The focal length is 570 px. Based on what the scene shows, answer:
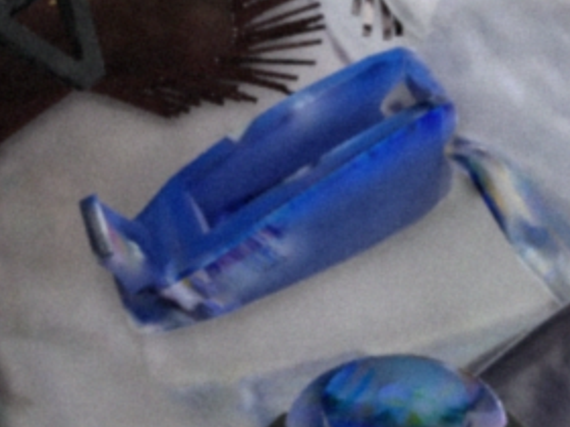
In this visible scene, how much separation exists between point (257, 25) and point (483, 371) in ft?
1.118

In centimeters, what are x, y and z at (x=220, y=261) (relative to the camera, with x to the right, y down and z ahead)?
(-3.5, 2.6, 30.9)

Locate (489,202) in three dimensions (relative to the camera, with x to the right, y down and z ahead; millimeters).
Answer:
(106, -5, 284)

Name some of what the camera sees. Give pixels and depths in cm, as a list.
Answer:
- blue tape dispenser (245, 230): 29.9 cm

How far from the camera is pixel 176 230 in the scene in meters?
0.322

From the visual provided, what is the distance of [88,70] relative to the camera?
288mm

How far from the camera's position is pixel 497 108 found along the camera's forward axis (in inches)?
12.02

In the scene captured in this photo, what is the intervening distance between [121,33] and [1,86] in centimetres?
11.4

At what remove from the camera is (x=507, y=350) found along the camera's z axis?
18.7 cm

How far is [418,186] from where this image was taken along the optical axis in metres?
0.324

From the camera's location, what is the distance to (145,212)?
0.338 meters

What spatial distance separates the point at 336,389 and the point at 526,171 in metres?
0.236

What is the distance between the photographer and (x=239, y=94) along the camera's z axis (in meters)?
0.417

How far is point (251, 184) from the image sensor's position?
350 mm
